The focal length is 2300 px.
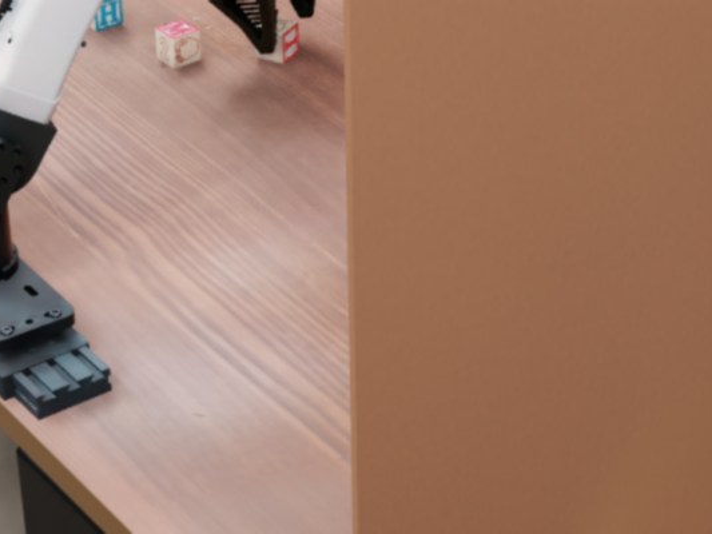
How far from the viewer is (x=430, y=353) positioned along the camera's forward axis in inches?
47.74

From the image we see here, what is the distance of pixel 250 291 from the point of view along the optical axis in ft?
5.73

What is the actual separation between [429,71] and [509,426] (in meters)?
0.25

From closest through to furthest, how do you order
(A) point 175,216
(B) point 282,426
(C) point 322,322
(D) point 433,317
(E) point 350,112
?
(E) point 350,112
(D) point 433,317
(B) point 282,426
(C) point 322,322
(A) point 175,216

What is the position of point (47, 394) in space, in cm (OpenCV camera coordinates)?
(-21.7, 9.0, 161.7)

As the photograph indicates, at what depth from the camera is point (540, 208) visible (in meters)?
1.21

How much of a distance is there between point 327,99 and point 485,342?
791 mm

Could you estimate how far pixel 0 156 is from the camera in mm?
1617

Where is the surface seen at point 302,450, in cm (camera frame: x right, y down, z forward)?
(-3.7, 12.6, 158.2)

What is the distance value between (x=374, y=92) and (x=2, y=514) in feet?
5.54

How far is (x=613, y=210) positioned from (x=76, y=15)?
1.676 feet

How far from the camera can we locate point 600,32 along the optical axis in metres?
1.18

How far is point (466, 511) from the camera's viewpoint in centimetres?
129.1

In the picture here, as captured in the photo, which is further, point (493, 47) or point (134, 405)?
point (134, 405)

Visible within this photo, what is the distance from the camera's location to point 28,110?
1.62 m

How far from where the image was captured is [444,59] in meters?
1.12

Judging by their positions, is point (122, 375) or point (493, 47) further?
point (122, 375)

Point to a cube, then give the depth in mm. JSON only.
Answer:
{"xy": [183, 38], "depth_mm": 2038}
